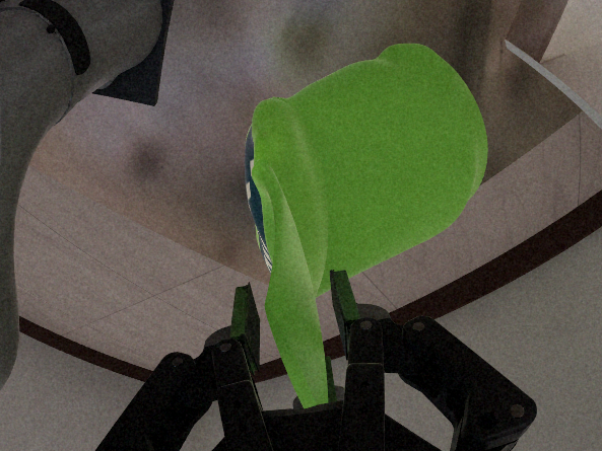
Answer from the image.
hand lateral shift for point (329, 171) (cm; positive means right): 3.4
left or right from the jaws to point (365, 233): right
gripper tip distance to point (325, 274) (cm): 14.2
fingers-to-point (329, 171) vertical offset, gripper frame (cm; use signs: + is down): -3.4
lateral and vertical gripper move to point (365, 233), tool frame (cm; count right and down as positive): (7.1, 2.6)
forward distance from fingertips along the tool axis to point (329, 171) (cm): 10.3
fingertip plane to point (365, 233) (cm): 11.7
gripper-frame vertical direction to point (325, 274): down
